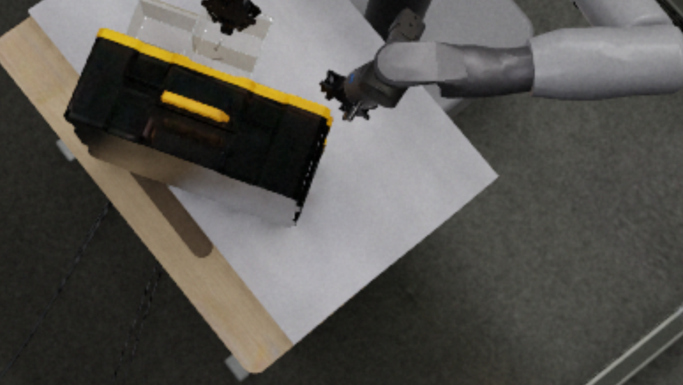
> Along the camera's depth axis, how much farther is the spot at <318, 295> than the spot at <299, 113>? No need to be exact.
0.3 meters.
> Measure the straight-line distance from the spot at <189, 150> to the spot at <352, 94>. No need to be exact.
0.3 meters.
> Which one is closer to the lens, the spot at <352, 94> or the spot at <530, 196>, in this image?
The spot at <352, 94>.
> Please compute the straight-line distance between the spot at <530, 196> and the spot at <299, 113>. No need to be exact.
1.2 meters.
